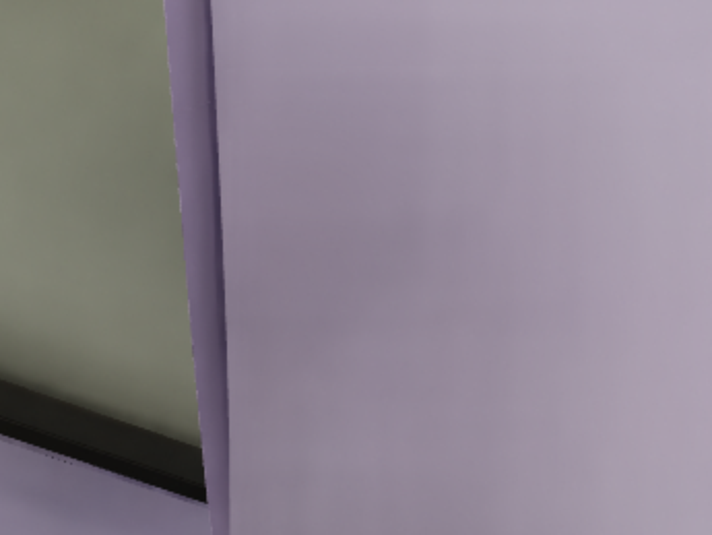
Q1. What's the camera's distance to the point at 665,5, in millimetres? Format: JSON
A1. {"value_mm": 89}

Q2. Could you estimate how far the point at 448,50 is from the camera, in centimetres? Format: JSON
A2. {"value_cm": 9}

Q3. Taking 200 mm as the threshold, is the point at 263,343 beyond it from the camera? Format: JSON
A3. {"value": false}

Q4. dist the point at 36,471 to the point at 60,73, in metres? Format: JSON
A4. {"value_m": 0.18}

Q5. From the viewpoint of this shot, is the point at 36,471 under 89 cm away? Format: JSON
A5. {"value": true}

